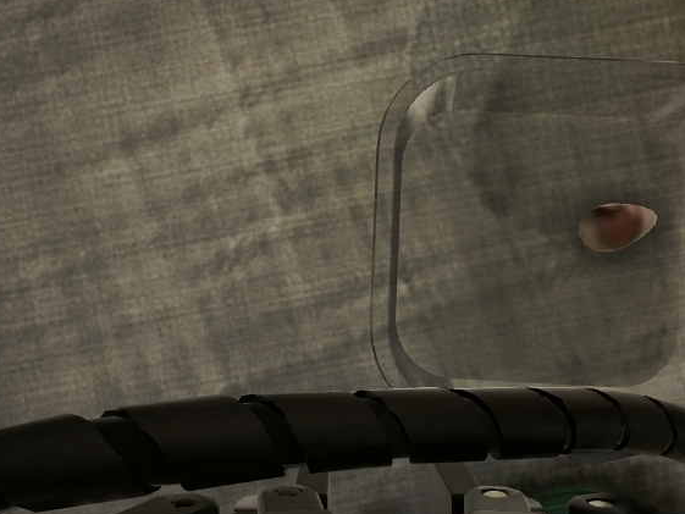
Seen from the camera, point column 248, row 357 lies at a depth of 7.8 in.
Seen from the camera, of point column 607, row 215 and point column 486, row 394 the further one is point column 607, row 215.
In this photo, of point column 554, row 431 and the almond at column 608, row 224, the one closer to the camera is point column 554, row 431.
The estimated depth of point column 106, row 504 from the camera is 7.8 in.
The almond at column 608, row 224 and point column 554, row 431 are 3.4 in apart.
Point column 36, row 288 has a depth from the camera of 7.8 in.
Point column 55, row 337 is at a depth of 7.8 in.
